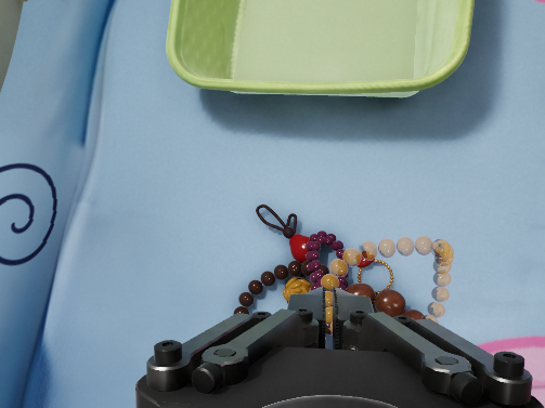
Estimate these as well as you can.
- From the viewpoint of this shot, is the dark brown bead bracelet @ [254, 287] under 20in away? Yes or no?
- Yes.
- Which of these is closer to the viewer: the red charm @ [288, 233] or pixel [490, 397]?
- Pixel [490, 397].
- Compare the depth of pixel [362, 24] and pixel [379, 344]; which is closer to the camera?
- Pixel [379, 344].
- Tell me how far into the scene pixel [137, 399] sits, measured from the camera.
- 4.9in.
- Any idea how far pixel [379, 344] is from the red charm @ [288, 233]?
- 7.9in.
- Along the viewing direction, how far away is the dark purple bead bracelet @ [320, 240]?
- 13.3in.
- Tell me the distance from the viewpoint to pixel [230, 44].
- 15.8in.
